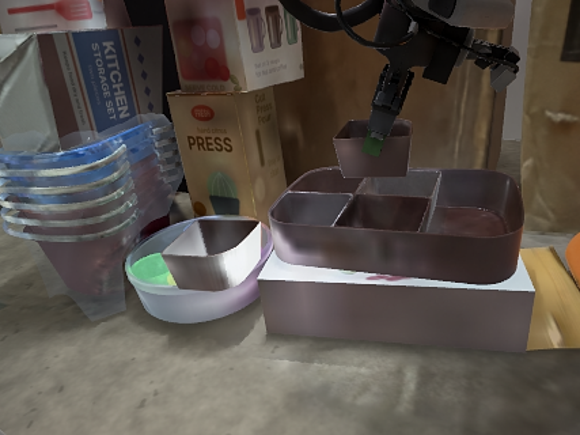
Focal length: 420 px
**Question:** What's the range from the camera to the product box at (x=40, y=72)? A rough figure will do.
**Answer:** About 52 centimeters.

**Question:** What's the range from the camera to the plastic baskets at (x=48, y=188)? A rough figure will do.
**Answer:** About 55 centimeters.

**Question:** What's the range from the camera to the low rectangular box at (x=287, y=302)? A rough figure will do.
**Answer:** About 52 centimeters.

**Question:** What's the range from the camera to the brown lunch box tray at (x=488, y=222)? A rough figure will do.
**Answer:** About 57 centimeters.

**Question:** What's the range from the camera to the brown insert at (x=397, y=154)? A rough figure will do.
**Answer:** About 53 centimeters.

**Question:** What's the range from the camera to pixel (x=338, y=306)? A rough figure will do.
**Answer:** About 50 centimeters.

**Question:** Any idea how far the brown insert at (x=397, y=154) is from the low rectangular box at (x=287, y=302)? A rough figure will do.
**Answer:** About 23 centimeters.

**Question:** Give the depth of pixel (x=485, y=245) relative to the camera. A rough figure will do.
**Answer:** About 43 centimeters.

